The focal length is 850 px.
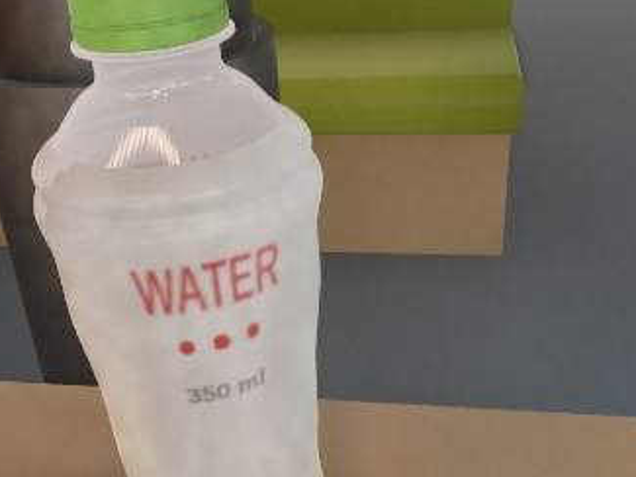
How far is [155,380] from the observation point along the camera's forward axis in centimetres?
18.2

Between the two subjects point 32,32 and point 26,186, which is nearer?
point 32,32

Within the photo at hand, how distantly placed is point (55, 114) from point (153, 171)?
0.23 metres

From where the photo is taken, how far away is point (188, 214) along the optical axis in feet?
0.54

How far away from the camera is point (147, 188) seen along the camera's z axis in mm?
162

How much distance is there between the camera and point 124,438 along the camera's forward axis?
202 millimetres

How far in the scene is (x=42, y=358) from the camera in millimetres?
469

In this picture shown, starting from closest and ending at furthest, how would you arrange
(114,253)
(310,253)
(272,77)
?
(114,253) → (310,253) → (272,77)

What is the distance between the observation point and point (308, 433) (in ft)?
0.69

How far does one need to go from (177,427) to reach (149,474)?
0.02m

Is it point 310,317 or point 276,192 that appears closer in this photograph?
point 276,192

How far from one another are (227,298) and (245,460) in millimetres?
45

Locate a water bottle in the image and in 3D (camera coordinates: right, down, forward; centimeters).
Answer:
(233, 182), at (-1.6, -1.1, 16.5)

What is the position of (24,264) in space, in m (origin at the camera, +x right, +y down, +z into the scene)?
(-0.151, 0.014, 0.433)

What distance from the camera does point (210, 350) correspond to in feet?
0.58

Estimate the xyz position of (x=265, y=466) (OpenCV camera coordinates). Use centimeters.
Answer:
(-1.3, 5.4, 19.9)

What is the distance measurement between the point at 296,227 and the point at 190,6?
4.7cm

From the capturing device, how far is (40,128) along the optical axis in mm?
382
